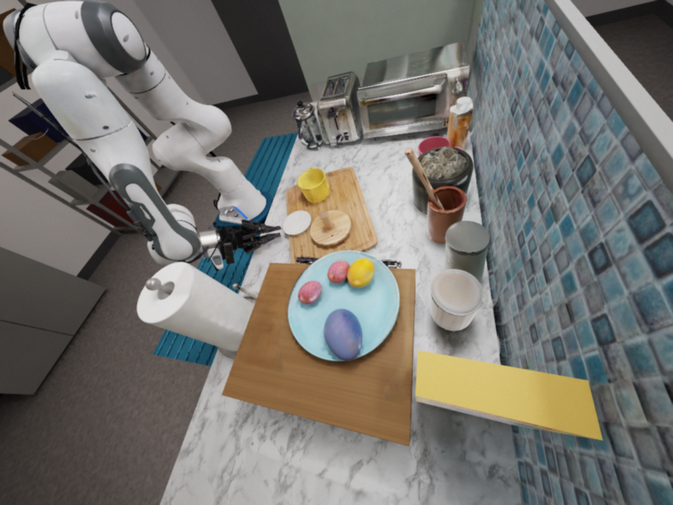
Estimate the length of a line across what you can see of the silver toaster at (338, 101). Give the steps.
Actual size: about 29.5 cm
Edges: (337, 74), (340, 145)
Size in the image = sqrt((340 - 337)^2 + (145 - 74)^2) = 71 px
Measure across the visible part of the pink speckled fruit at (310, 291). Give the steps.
Actual size: about 6.3 cm
Edges: (300, 302), (319, 282)
Size in the image = sqrt((319 - 300)^2 + (302 - 282)^2) = 28 px
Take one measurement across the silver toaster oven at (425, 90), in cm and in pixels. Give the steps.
Actual size: about 36.9 cm
Edges: (358, 100), (467, 84)
Size in the image = sqrt((467 - 358)^2 + (100 - 84)^2) = 110 px
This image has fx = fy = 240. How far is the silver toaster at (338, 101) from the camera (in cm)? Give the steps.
Distance = focal length * actual size / size in the image = 240 * 29.5 / 71 = 99.7 cm
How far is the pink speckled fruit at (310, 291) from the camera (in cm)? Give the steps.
Distance = focal length * actual size / size in the image = 240 * 6.3 / 28 = 54.0 cm
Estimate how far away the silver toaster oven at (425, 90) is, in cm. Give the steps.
Distance = focal length * actual size / size in the image = 240 * 36.9 / 110 = 80.5 cm
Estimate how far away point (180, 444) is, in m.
1.455
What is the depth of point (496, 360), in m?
0.544
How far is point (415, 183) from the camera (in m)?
0.727
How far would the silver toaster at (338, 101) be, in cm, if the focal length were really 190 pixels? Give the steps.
Distance = focal length * actual size / size in the image = 190 * 29.5 / 71 = 78.9 cm
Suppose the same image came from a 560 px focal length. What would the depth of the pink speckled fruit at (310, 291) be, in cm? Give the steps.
Distance = focal length * actual size / size in the image = 560 * 6.3 / 28 = 126.0 cm
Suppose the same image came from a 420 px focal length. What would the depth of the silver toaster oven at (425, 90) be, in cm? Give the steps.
Distance = focal length * actual size / size in the image = 420 * 36.9 / 110 = 140.9 cm
